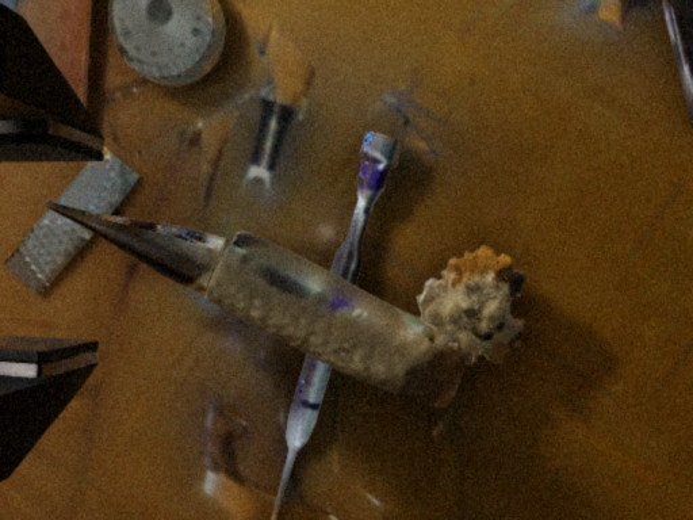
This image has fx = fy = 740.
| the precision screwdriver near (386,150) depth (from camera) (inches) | 7.7 |
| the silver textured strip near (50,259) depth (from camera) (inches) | 8.6 |
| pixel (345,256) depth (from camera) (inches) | 7.8 |
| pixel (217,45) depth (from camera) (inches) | 8.2 |
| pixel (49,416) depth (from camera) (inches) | 5.7 |
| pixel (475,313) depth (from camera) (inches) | 7.1 |
